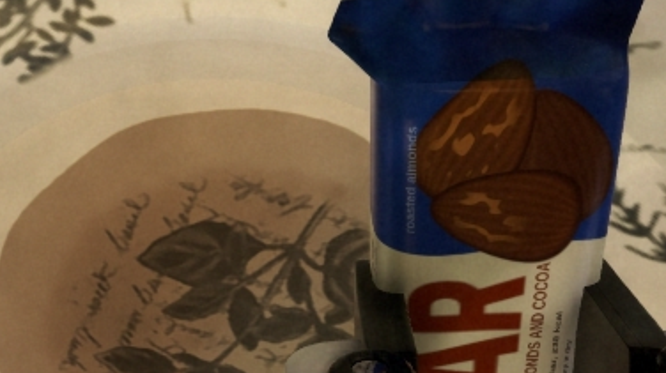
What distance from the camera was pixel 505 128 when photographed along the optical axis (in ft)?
0.454

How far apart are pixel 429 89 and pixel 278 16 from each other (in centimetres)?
9.2

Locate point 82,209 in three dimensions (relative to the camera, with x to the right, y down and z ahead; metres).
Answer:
(-0.068, 0.006, 0.252)

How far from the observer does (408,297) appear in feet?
0.501

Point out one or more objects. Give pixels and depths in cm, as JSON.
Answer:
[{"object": "wrapped snack bar", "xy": [470, 59], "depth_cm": 13.7}]

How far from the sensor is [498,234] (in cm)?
14.7

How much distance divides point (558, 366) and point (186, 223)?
12.4 cm

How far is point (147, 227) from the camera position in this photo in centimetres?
25.6

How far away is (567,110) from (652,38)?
0.064 metres

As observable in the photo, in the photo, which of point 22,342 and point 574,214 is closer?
point 574,214

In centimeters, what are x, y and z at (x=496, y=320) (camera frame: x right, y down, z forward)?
(2.6, 2.2, 15.5)

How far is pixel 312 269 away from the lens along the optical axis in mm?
264

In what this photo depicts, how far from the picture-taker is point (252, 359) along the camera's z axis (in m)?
0.281

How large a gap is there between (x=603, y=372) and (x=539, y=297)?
0.015 meters

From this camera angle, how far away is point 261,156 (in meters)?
0.245

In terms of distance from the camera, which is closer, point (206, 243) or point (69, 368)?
point (206, 243)

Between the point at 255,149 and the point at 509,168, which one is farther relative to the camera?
the point at 255,149

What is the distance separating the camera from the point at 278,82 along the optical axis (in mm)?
234
